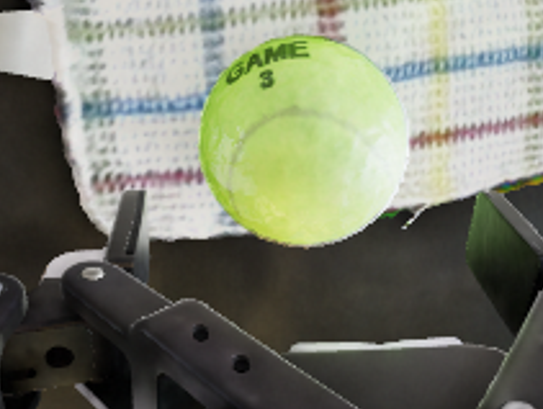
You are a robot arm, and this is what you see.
distance from the tennis ball seen at 292,160 to the point at 129,302 (cm):
8.1
nearer the camera, the point at 101,204 or the tennis ball seen at 292,160:
tennis ball seen at 292,160
point-to-point distance the point at 101,204–the point at 431,363 (cm):
17.4
the point at 464,235 camera distance (cm):
27.5
